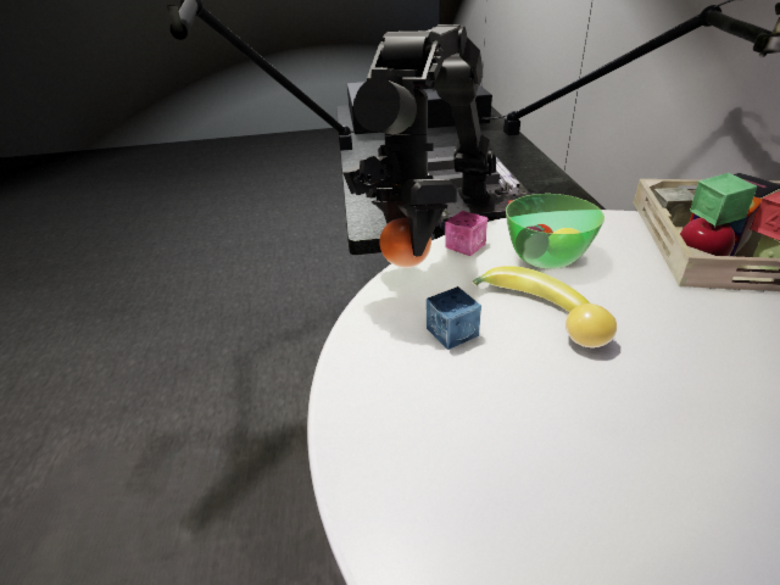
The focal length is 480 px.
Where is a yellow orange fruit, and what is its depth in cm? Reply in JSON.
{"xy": [592, 317], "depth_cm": 59.8}
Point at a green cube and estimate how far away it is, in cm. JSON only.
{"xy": [733, 199], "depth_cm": 70.7}
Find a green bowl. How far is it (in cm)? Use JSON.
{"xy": [557, 254], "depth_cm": 73.5}
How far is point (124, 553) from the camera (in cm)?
151.0
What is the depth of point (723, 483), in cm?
46.5
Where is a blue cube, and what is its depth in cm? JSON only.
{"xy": [455, 311], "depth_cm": 62.5}
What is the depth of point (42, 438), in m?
1.907
